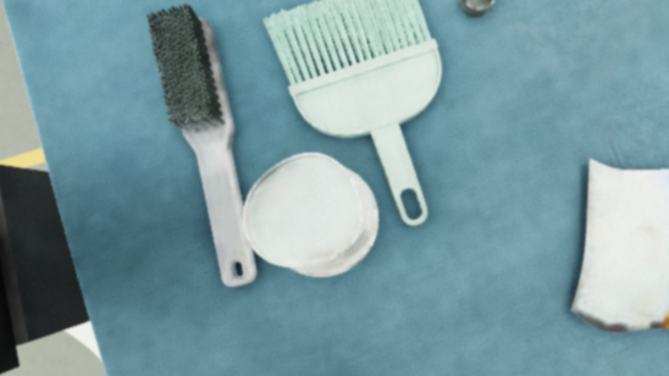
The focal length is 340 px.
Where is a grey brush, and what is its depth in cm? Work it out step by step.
Position in the image: (206, 128)
Endpoints: (175, 7), (237, 285)
Size in pixels = √((237 − 175)² + (285 − 7)²) = 285 px
Real size ≈ 20.5 cm
Depth = focal length × real size / size in pixels = 340 × 20.5 / 285 = 24.5 cm
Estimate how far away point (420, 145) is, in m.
0.266
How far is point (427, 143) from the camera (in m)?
0.266
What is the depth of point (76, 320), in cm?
29.4
